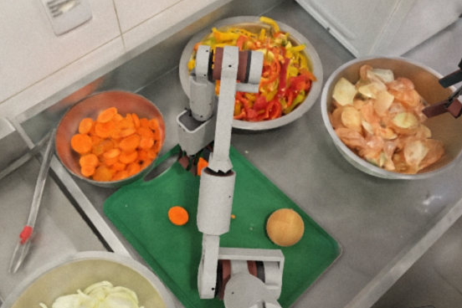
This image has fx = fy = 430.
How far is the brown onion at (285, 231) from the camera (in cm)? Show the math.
True size ≈ 7.4 cm
Edge pixels: (285, 208), (285, 246)
Size in pixels = 246 − 208 = 38 px
Depth = focal length × true size ÷ size in pixels = 430 × 7.4 ÷ 38 = 83.7 cm
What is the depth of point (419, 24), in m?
1.026
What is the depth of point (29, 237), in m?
0.845
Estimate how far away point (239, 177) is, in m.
0.958
